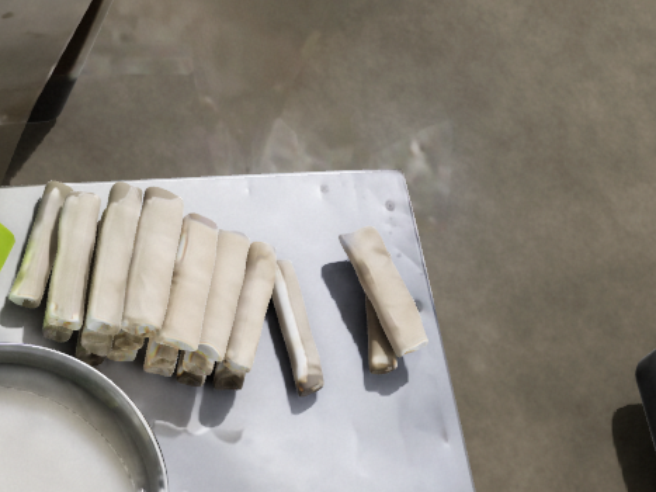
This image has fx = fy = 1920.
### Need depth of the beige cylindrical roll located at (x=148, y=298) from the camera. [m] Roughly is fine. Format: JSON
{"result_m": 1.3}

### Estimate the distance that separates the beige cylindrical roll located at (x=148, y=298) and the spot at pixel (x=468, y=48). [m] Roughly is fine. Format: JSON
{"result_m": 1.1}

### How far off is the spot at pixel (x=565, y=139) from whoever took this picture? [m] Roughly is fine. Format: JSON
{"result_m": 2.3}

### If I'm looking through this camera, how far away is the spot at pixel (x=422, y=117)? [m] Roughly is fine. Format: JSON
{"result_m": 2.3}

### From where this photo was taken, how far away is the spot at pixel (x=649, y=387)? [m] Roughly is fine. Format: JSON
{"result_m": 2.1}

